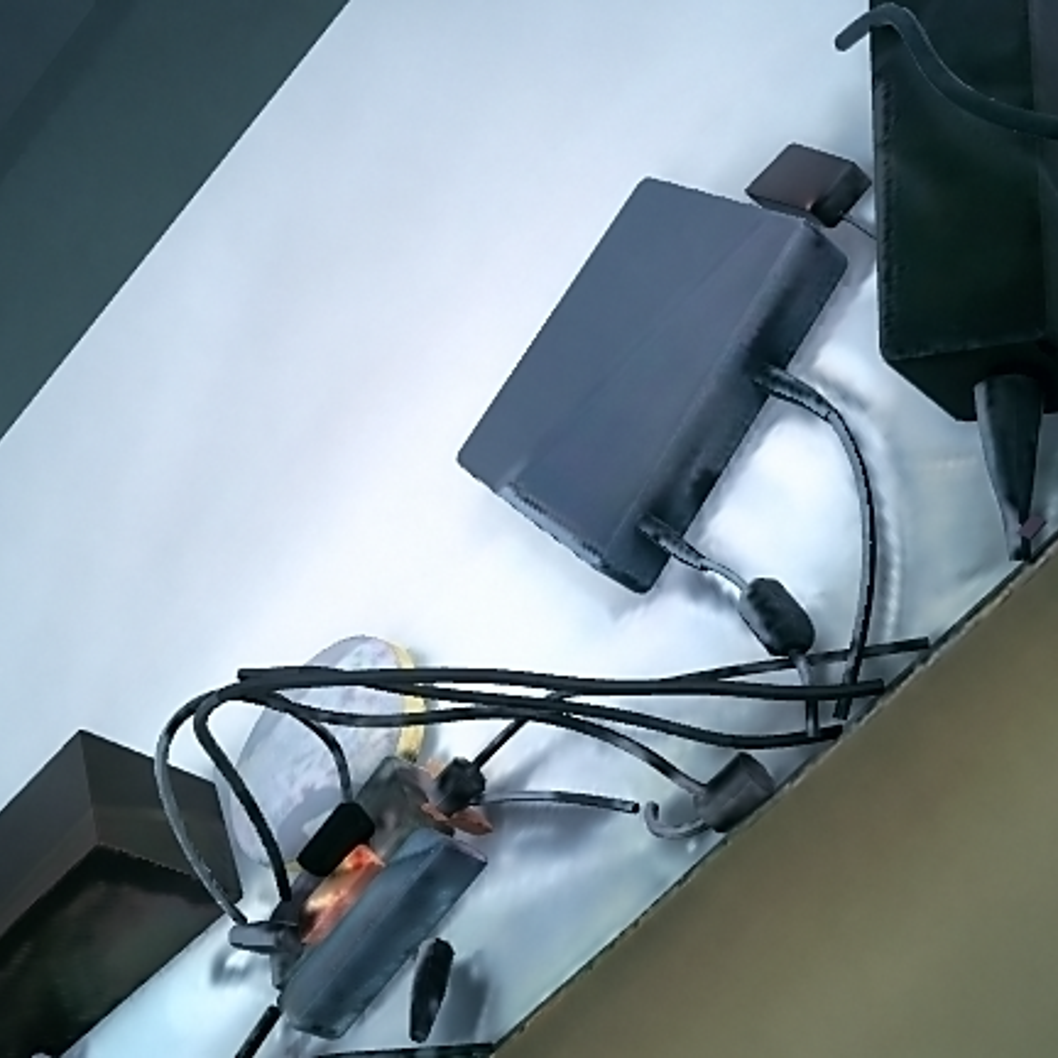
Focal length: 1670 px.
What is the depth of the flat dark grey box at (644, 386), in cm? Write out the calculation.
Actual size: about 14.7 cm
Edges: (546, 533), (763, 208)
Apparent size = sqrt((763 - 546)^2 + (533 - 208)^2) = 391 px
Depth = focal length * actual size / apparent size = 1670 * 14.7 / 391 = 62.8 cm
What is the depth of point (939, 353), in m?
0.507
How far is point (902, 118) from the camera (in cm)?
56.6
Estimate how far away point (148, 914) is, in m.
0.726
